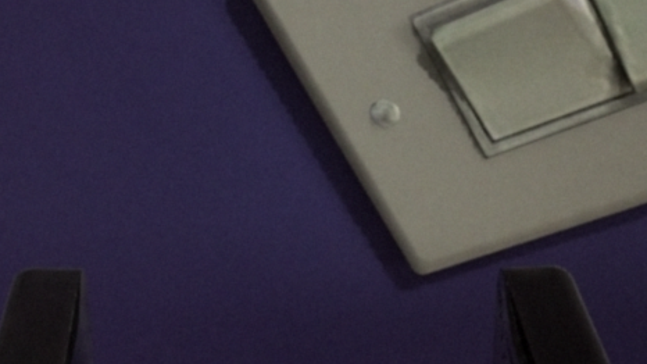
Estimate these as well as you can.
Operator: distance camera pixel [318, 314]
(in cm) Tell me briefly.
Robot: Pixel [318, 314] sits about 36.5 centimeters away.
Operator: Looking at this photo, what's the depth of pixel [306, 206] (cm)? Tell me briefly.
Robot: Its depth is about 35.0 centimeters.
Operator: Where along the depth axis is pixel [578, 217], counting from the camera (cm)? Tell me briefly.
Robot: It's 32.5 centimeters away.
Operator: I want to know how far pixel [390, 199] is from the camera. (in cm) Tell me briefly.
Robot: It's 33.4 centimeters away.
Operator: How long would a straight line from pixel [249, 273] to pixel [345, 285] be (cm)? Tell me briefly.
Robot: About 2.3 centimeters.
